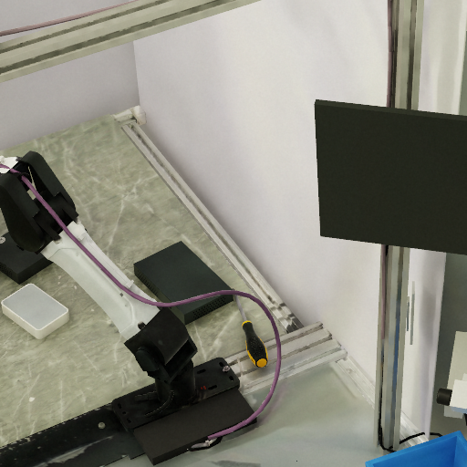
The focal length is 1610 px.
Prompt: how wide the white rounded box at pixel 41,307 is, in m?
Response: 0.07 metres.

